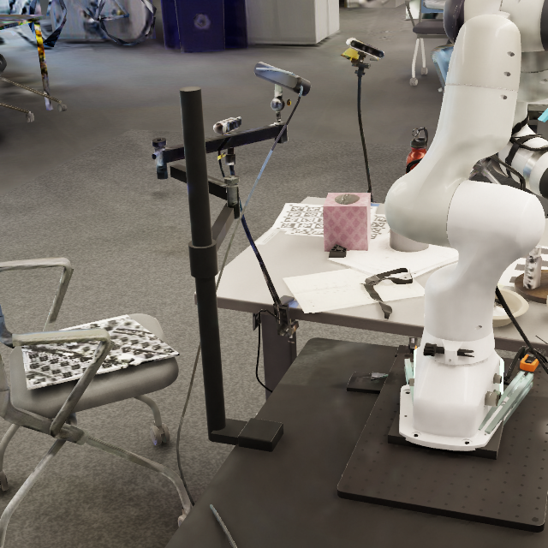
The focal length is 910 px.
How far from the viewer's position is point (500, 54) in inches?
52.76

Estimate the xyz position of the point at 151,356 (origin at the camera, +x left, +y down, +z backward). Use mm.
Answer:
(324, 218, -2406)

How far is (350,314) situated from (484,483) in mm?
741

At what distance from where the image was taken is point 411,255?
2.334 m

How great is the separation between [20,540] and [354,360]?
50.83 inches

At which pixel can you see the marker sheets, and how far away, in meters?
(312, 224), 2.580 meters

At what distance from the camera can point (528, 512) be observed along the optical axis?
4.236 ft

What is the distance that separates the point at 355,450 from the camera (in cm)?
144.9

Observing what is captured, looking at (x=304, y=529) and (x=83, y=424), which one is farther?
(x=83, y=424)

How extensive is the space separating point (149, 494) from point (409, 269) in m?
1.071

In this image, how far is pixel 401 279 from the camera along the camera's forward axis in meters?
2.184

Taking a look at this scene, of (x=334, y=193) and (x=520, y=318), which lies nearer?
(x=520, y=318)

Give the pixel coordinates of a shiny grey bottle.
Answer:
(532,265)

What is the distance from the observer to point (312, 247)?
2435mm

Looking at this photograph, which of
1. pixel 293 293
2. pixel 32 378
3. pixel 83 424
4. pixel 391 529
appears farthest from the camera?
pixel 83 424

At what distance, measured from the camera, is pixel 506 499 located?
4.330ft

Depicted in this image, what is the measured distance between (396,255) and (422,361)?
874mm

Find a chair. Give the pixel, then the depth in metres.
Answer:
(32, 402), 2.295 metres

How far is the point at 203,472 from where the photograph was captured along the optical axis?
277.8 centimetres

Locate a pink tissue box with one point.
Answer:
(342,229)

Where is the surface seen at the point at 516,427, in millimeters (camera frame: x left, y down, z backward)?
(-397, 251, -1489)

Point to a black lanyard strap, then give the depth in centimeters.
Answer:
(371,279), 219.1 centimeters

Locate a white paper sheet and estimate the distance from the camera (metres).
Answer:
(307, 294), 2.152 metres
